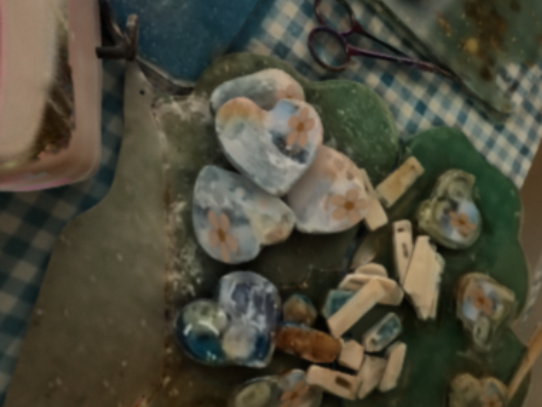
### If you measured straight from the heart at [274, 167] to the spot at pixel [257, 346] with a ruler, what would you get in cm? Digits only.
9.1

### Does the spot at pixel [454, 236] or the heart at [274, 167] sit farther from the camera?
spot at pixel [454, 236]

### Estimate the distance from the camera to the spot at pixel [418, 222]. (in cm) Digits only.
19.6

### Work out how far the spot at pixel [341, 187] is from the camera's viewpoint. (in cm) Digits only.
17.8

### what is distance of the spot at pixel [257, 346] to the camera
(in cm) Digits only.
17.0

